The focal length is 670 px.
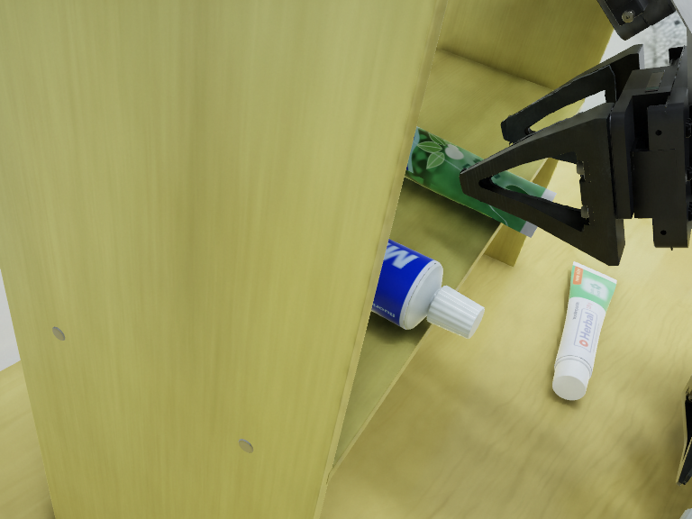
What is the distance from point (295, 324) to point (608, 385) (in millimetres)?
417

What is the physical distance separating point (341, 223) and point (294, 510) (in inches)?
5.17

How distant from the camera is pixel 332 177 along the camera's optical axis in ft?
0.527

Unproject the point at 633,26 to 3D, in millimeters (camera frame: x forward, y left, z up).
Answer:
(290, -124, 101)

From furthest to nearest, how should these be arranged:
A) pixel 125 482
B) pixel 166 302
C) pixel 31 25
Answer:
pixel 125 482 → pixel 166 302 → pixel 31 25

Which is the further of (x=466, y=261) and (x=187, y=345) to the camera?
(x=466, y=261)

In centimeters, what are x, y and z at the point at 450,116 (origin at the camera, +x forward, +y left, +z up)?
(46.7, -7.3, 9.9)

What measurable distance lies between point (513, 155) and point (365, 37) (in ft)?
0.610

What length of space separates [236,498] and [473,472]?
233 millimetres

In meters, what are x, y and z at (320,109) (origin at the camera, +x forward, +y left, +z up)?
(0.152, 0.006, 0.034)

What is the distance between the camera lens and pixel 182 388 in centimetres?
24.3

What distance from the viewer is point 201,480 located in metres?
0.271

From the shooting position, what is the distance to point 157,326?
230 mm

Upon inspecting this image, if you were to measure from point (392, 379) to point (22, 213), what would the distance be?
0.498 ft

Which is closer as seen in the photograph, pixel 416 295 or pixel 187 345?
pixel 187 345

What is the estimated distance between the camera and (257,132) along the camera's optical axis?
0.165 m

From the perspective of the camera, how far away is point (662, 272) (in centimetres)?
67.0

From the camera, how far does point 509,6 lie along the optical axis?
518 millimetres

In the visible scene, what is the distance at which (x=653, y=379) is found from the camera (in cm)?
54.9

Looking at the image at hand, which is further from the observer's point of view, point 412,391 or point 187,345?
point 412,391

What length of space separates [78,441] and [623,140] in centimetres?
27.2

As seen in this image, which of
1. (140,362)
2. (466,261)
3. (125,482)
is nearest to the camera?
(140,362)

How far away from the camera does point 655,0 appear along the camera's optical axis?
281 mm
